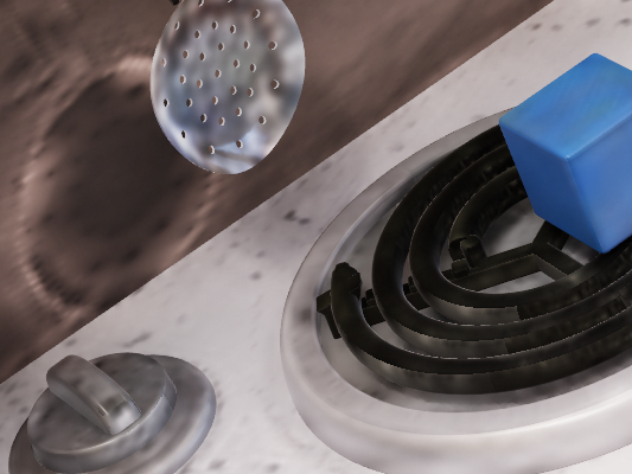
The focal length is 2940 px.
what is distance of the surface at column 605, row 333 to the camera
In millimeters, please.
659 millimetres.
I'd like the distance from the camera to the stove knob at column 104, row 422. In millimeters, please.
I'd estimate 706 millimetres.
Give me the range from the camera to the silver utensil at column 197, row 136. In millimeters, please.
The silver utensil at column 197, row 136 sits about 691 millimetres away.
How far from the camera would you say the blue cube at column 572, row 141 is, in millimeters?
It's roughly 668 millimetres from the lens.
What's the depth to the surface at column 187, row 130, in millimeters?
Approximately 689 millimetres.
